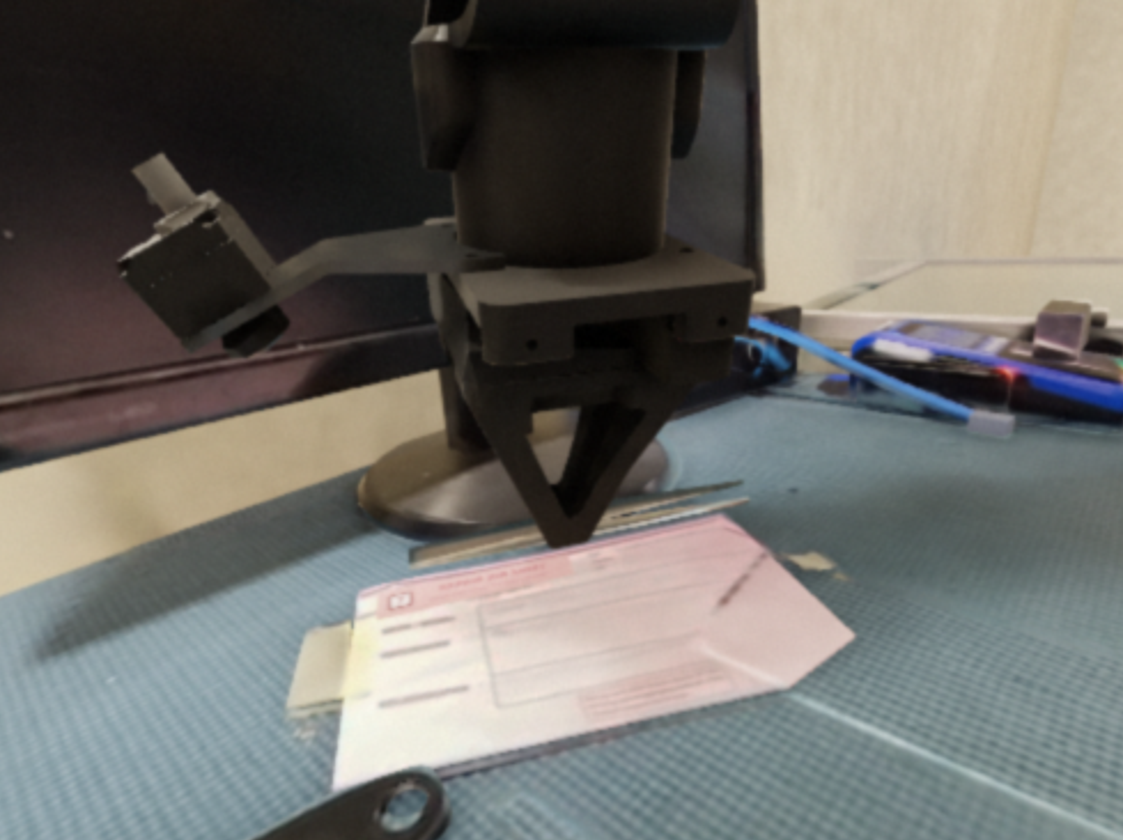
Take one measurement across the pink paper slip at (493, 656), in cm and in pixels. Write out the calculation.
Physical span ≈ 17.7 cm
Edge pixels: (287, 703), (803, 587)
Apparent span = √((803 − 287)² + (703 − 587)²) = 529 px
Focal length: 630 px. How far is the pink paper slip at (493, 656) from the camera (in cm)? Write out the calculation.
Depth = focal length × physical span ÷ apparent span = 630 × 17.7 ÷ 529 = 21.1 cm
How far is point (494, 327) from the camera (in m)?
0.13
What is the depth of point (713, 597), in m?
0.23
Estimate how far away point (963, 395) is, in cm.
38.7
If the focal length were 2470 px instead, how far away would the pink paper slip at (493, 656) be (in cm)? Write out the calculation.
Depth = focal length × physical span ÷ apparent span = 2470 × 17.7 ÷ 529 = 82.6 cm
